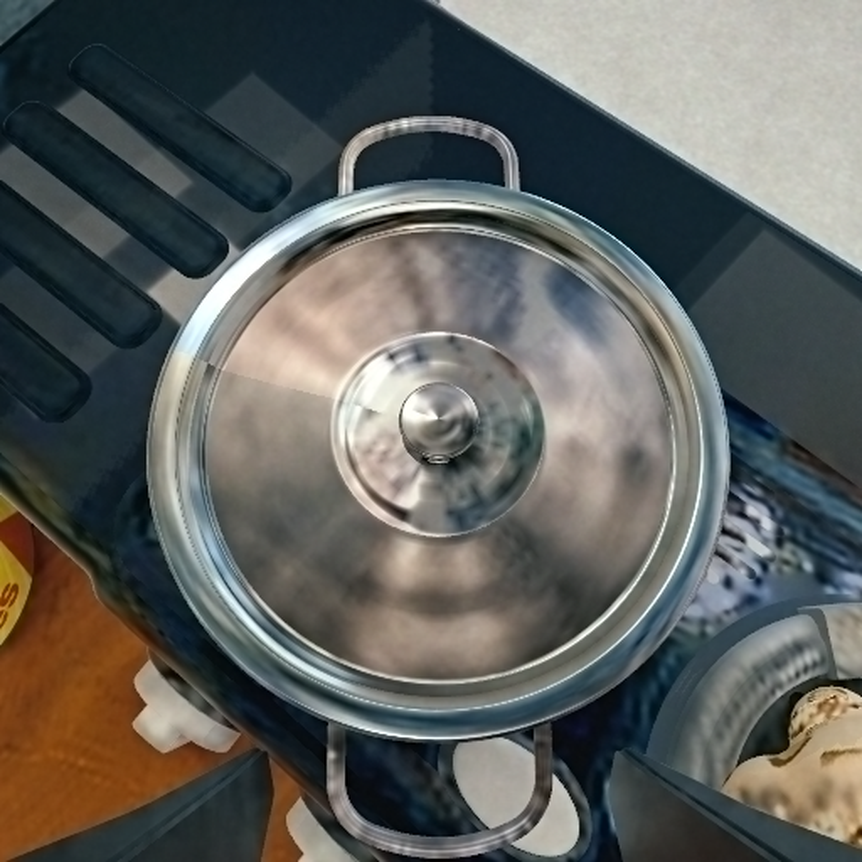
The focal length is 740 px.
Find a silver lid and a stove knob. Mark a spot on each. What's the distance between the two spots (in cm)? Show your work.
Silver lid: pixel (495, 489), depth ≈ 12.2 cm
Stove knob: pixel (175, 721), depth ≈ 16.2 cm
Offset across the image ≈ 8.6 cm
Depth offset = 16.2 - 12.2 = 4.0 cm
Distance = √(offset across the image² + depth offset²) = √(8.6² + 4.0²) = 9.5 cm
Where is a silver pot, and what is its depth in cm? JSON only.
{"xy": [537, 803], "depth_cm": 11.5}
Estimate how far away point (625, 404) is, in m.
0.129
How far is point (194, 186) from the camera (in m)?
0.187
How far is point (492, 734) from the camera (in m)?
0.112
